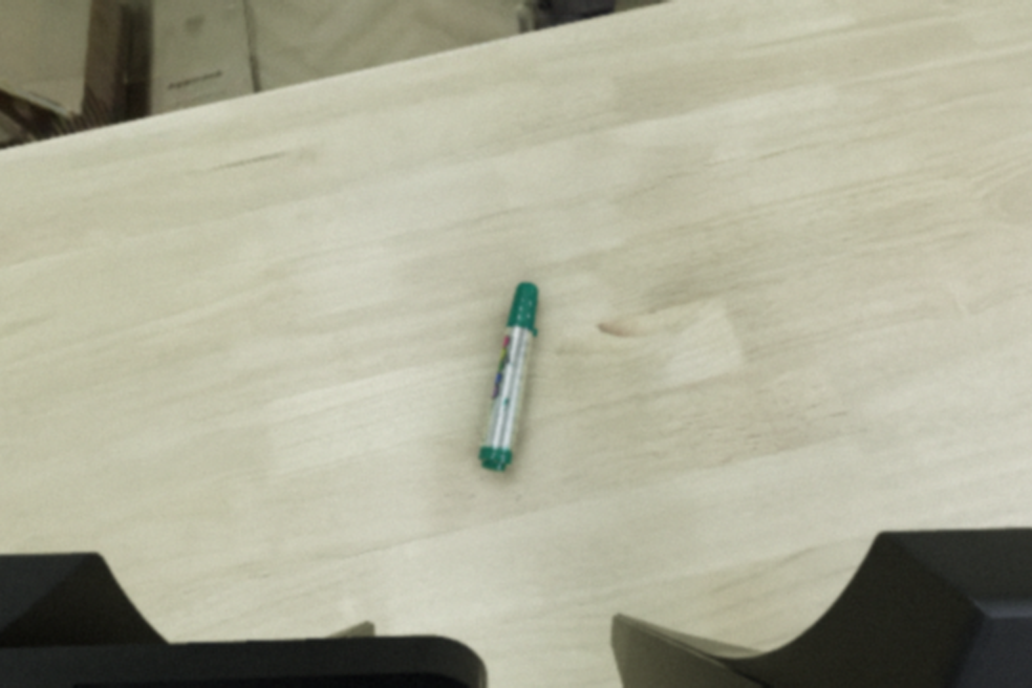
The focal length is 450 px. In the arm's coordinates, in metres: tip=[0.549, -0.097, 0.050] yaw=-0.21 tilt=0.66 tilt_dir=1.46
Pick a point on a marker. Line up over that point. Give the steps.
Marker: pixel (507, 383)
Going straight down, the gripper lands at: (508, 575)
Offset right in the picture ≈ 0.003 m
Offset up in the picture ≈ 0.104 m
Picture right, in the arm's axes = (cos(yaw), sin(yaw)) = (cos(-0.21), sin(-0.21)) = (0.978, -0.208)
Picture up, in the arm's axes = (-sin(yaw), cos(yaw)) = (0.208, 0.978)
Move = offset right × picture right + offset up × picture up = 0.003 × (0.978, -0.208) + 0.104 × (0.208, 0.978) = (0.025, 0.101) m
New position = tip + move = (0.549, -0.097) + (0.025, 0.101) = (0.574, 0.004) m
Distance to move = √(0.025² + 0.101²) = 0.104 m
Already lined up (within 0.02 m)? 0.104 ≥ 0.02, so no
